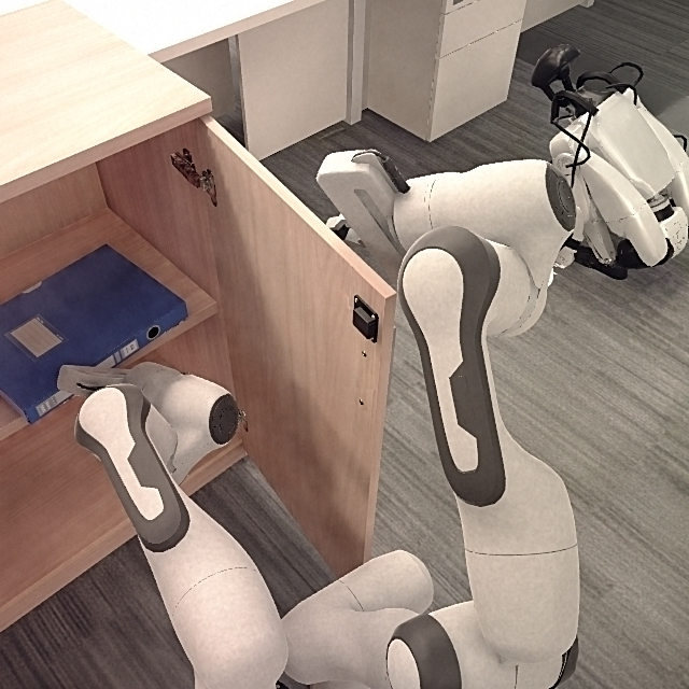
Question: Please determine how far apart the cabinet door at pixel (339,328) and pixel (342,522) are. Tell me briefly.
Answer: Roughly 0.46 m in a straight line.

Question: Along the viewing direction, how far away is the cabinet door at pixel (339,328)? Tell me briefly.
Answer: Roughly 0.92 m from the viewpoint.

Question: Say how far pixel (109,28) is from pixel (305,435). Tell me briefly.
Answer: My estimate is 0.88 m.

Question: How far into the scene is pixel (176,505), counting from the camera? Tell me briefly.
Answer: Pixel (176,505) sits about 0.83 m away.

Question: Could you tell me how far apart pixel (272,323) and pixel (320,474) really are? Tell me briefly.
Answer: I'd say 0.29 m.

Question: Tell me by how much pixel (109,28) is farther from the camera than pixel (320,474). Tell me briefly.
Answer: Roughly 0.19 m.

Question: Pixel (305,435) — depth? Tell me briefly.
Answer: I'd estimate 1.22 m.

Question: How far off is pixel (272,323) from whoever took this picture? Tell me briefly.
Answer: Estimated at 1.12 m.

